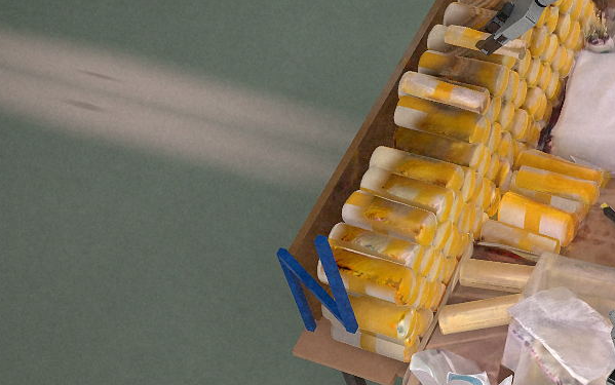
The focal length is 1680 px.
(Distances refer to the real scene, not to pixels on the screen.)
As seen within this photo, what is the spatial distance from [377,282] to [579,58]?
1.196 metres

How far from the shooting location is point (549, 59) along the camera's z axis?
4941 millimetres

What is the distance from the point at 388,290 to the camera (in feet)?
14.209

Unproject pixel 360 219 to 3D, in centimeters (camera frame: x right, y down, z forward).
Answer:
(14.3, 7.1, 449.5)

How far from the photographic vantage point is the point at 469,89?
4.617 metres

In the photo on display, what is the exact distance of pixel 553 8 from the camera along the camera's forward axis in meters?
4.887

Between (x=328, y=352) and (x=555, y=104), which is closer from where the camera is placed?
(x=328, y=352)

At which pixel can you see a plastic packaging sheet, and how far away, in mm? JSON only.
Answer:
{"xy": [578, 339], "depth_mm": 4516}

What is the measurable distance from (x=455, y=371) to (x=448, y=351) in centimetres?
5.9

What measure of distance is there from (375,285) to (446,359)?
1.348ft

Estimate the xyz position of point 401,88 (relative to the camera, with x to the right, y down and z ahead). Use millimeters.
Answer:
(263, -289, 4680)

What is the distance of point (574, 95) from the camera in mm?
5049

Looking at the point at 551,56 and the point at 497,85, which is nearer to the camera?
the point at 497,85

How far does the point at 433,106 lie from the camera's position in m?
4.653

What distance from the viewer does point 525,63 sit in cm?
482.0

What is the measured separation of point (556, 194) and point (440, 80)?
1.555ft

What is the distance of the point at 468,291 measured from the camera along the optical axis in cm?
482.8
